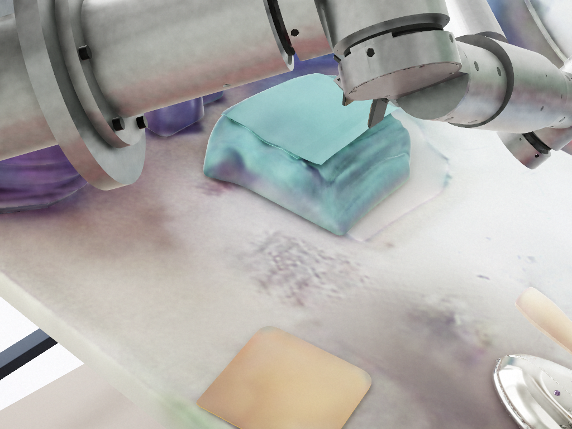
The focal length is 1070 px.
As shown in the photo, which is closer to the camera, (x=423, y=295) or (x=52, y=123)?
(x=52, y=123)

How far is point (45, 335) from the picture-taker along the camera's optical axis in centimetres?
201.8

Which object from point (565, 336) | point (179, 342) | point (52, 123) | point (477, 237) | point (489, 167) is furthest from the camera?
point (489, 167)

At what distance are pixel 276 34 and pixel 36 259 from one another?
0.766 meters

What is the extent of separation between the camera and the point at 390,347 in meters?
1.305

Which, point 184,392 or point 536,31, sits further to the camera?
point 536,31

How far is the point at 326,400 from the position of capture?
122.8cm

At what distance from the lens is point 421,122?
5.536ft

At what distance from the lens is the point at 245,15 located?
0.641 metres

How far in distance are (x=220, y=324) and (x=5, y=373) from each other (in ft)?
2.653

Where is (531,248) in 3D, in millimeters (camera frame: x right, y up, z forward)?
(339, -47, 1479)

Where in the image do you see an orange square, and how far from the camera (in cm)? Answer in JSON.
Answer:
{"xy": [255, 397], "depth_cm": 121.9}

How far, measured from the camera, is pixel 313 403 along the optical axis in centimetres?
122.3

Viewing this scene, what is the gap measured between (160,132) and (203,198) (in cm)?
15.1

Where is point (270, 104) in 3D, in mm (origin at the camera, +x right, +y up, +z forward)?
(-23, 160, 1560)

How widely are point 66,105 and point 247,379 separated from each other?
66.9 cm

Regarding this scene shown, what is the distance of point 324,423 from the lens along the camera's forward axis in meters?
1.201

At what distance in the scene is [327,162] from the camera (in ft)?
4.860
